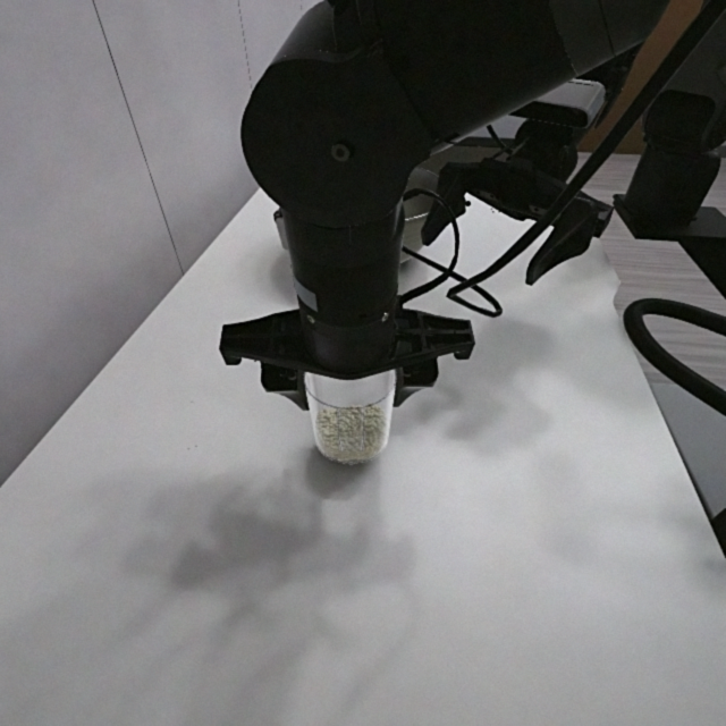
In terms of distance to the camera, which is greater: point column 40, row 453 or point column 438, row 339?
Answer:
point column 40, row 453
Is it the case that point column 702, row 79 is closer to the camera than point column 92, row 540?
Answer:
no
Depth estimate for point column 79, row 73, please.
Answer:
17.6 inches
